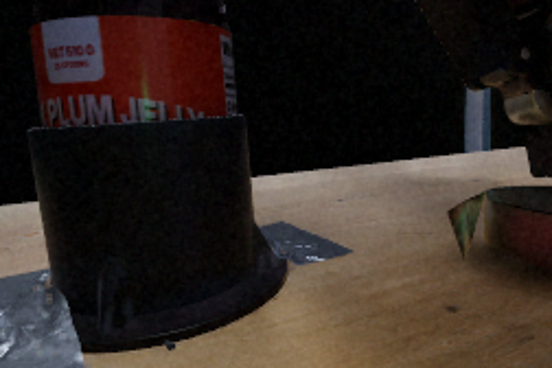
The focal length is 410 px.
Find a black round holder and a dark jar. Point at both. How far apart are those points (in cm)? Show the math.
Black round holder: at (178, 211), depth: about 13.5 cm
Dark jar: at (161, 36), depth: about 13.0 cm
Difference across the image: about 5.7 cm
Depth difference = 13.5 - 13.0 = 0.5 cm
Total distance = sqrt(difference across the image^2 + depth difference^2) = sqrt(5.7^2 + 0.5^2) = 5.7 cm
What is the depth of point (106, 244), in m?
0.131
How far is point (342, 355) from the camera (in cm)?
11.6
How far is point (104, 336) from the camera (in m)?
0.124
